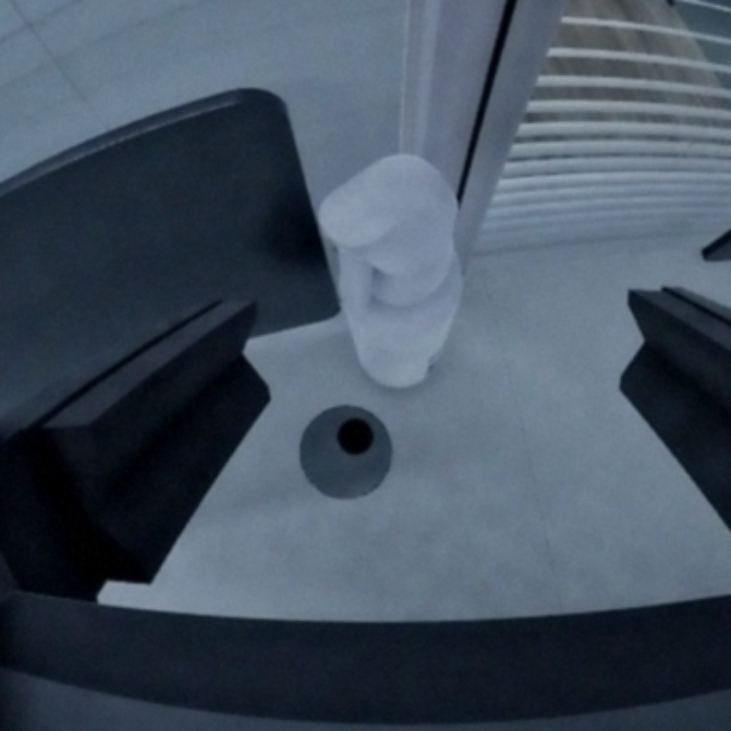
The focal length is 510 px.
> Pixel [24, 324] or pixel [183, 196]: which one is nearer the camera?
Pixel [183, 196]
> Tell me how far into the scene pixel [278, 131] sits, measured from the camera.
17.5 centimeters
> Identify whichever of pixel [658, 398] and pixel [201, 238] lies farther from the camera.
Pixel [201, 238]
